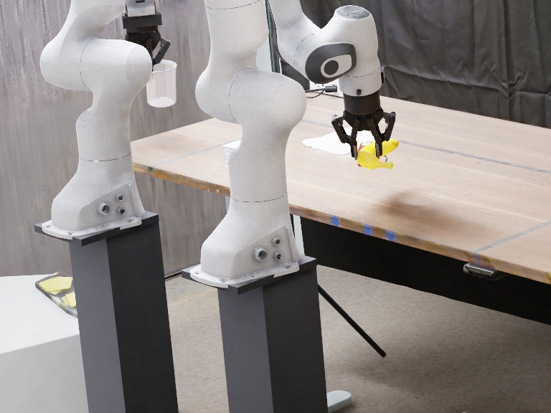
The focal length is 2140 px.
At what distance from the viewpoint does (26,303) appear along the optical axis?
5.77 metres

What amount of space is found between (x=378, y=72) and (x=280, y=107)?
1.460 feet

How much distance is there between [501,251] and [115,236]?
0.84 m

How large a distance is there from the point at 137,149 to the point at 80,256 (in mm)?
589

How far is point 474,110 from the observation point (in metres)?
5.14

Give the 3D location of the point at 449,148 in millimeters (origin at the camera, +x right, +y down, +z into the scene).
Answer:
(396, -131, 4867)

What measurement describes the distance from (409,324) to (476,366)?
40.3 centimetres

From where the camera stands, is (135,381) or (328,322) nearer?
(135,381)

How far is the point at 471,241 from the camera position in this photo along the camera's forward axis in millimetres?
4222

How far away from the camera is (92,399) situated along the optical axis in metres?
4.67

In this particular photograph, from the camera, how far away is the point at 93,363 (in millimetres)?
4625

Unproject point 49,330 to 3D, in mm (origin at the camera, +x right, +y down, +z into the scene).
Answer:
(-586, 321, 5555)

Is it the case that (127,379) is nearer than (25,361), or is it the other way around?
(127,379)

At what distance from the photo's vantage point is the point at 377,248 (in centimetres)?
553.1

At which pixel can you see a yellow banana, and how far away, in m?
(367, 151), 4.479 m

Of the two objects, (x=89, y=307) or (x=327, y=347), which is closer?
(x=89, y=307)

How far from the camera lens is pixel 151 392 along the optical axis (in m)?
4.62

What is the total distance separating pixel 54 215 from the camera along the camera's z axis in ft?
14.70
